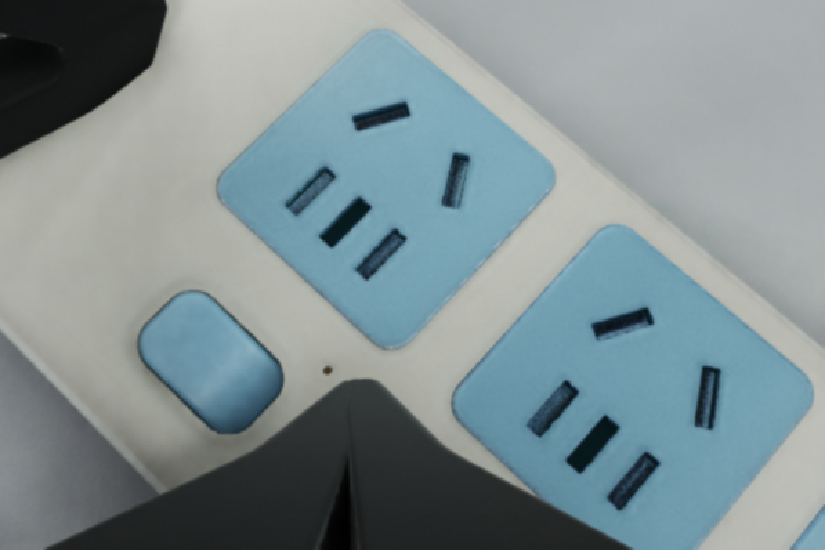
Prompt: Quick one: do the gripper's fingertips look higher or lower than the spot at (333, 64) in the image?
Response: Lower.

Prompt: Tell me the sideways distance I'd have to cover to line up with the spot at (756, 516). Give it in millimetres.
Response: 47 millimetres right.

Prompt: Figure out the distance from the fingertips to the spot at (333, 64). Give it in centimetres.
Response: 5.4 centimetres.

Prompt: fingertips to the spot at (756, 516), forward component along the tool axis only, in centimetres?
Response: 0.7 centimetres.

